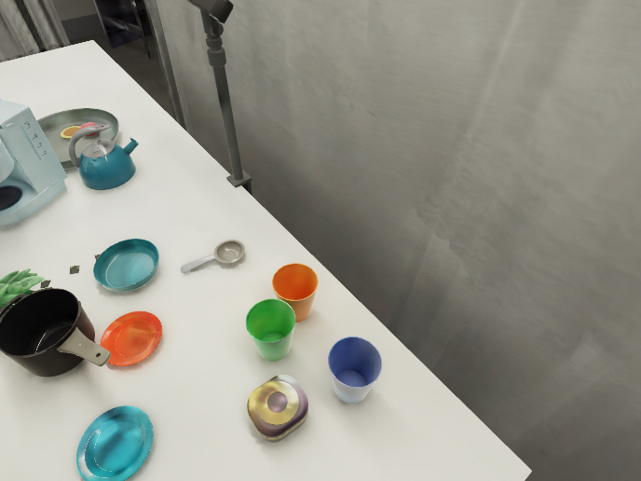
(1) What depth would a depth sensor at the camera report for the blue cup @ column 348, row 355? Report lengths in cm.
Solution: 61
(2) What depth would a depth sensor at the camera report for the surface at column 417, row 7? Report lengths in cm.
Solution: 68
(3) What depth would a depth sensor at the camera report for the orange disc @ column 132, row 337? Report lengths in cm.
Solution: 66
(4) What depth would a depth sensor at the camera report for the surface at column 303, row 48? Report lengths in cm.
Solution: 97
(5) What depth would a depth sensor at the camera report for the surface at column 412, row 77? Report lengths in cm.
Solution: 76
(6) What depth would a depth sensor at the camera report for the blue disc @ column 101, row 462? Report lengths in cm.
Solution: 54
